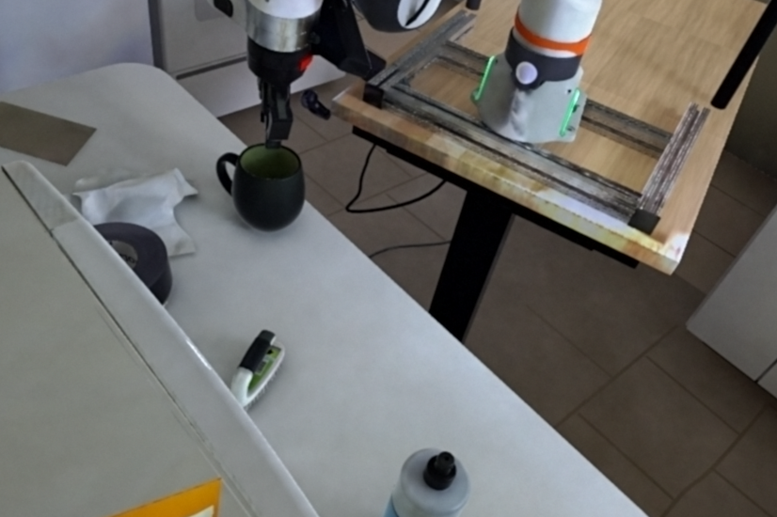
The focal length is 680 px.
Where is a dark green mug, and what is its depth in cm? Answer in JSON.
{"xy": [275, 198], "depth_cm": 93.2}
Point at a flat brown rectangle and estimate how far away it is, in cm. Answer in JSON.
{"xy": [24, 124], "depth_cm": 109.5}
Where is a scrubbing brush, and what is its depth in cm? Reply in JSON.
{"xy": [245, 385], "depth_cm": 76.0}
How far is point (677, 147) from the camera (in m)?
1.167
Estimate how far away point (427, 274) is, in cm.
205.5
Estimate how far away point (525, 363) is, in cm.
187.7
